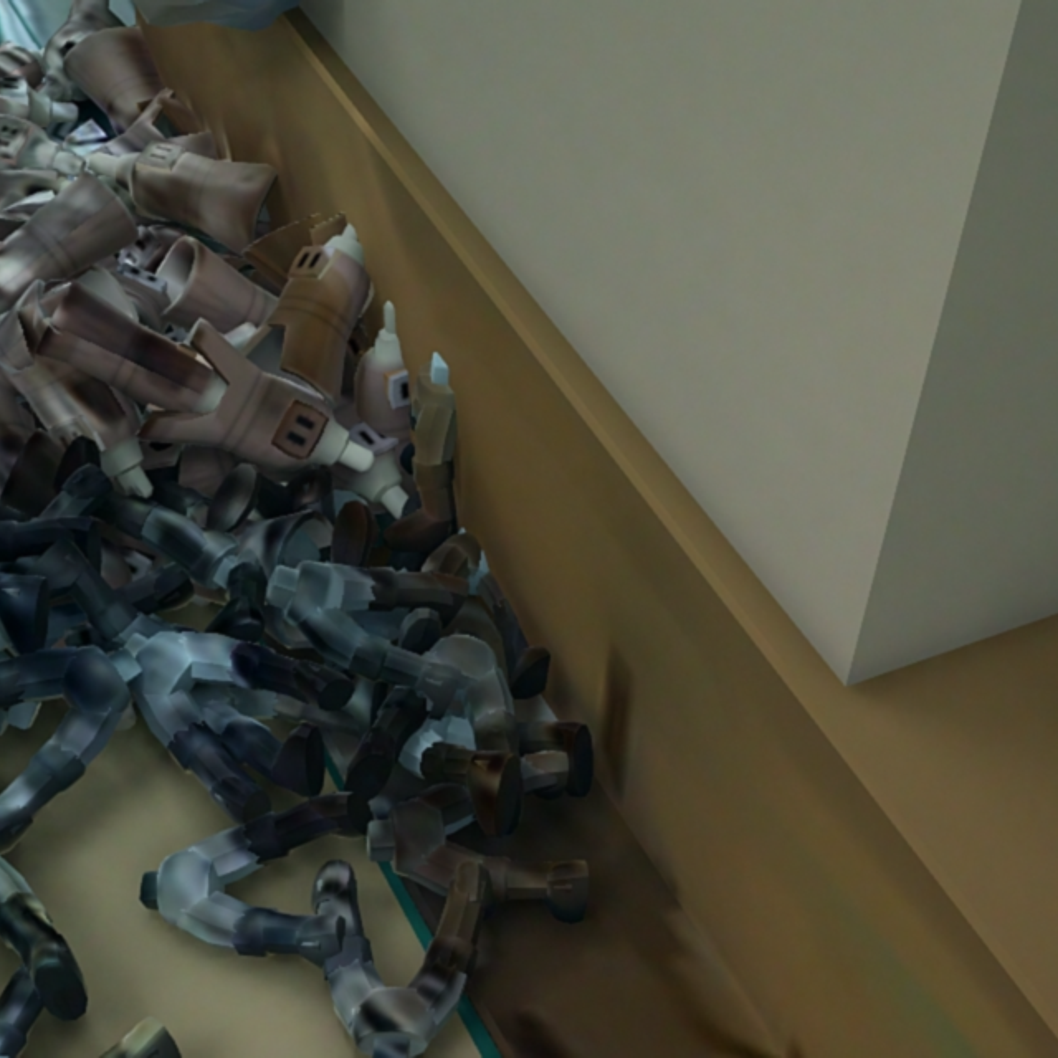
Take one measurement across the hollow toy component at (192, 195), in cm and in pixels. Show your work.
Actual span ≈ 3.9 cm
Opposite edges: (114, 179), (267, 212)
Span in the image = √((267 - 114)² + (212 - 179)²) = 157 px
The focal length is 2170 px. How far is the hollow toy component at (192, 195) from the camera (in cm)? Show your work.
Distance = focal length · actual span / span in the image = 2170 · 3.9 / 157 = 53.9 cm
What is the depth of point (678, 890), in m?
0.449
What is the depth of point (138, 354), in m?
0.475
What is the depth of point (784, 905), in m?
0.409
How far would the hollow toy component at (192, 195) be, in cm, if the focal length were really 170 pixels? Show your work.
Distance = focal length · actual span / span in the image = 170 · 3.9 / 157 = 4.2 cm
